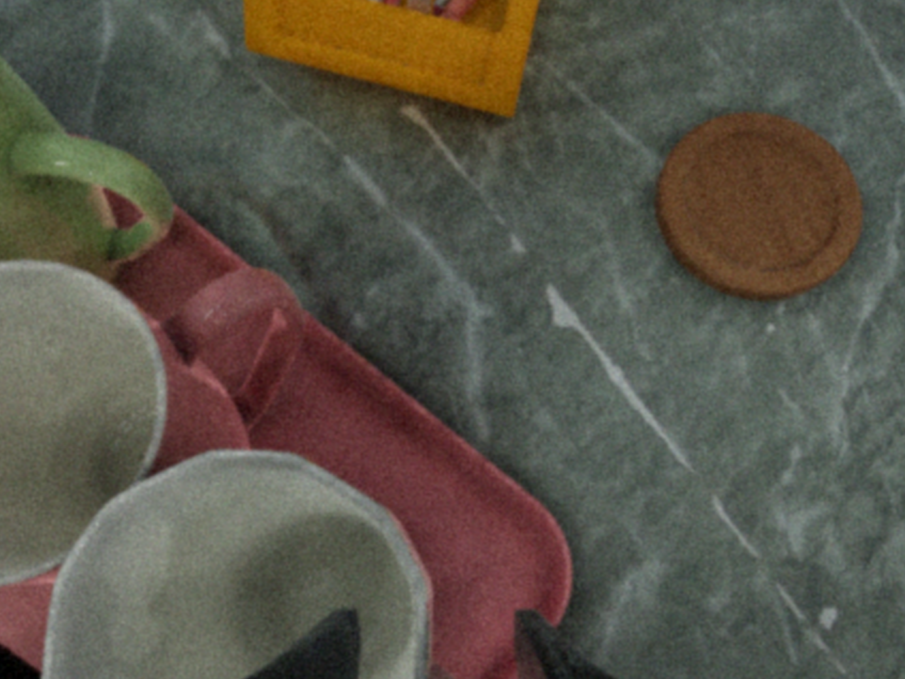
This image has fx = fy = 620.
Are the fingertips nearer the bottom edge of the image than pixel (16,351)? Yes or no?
Yes.

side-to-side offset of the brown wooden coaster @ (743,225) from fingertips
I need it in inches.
My estimate is 5.4 in to the right.

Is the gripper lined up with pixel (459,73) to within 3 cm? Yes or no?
no

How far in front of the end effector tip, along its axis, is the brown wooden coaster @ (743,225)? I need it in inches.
About 7.2 in, forward only.

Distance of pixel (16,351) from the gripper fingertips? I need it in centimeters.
Around 15.8 cm, I'd say.

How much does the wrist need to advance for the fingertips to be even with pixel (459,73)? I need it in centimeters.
About 21.1 cm along the axis.

